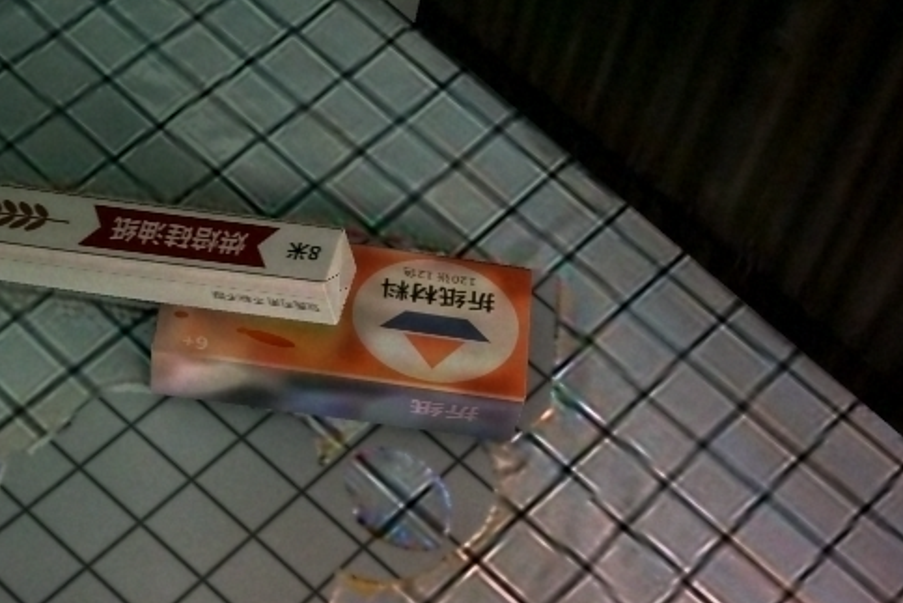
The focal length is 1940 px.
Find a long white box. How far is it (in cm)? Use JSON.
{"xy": [32, 217], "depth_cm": 107.5}
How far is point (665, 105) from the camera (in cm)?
135.5
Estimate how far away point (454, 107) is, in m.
1.264
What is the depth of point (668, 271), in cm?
122.6
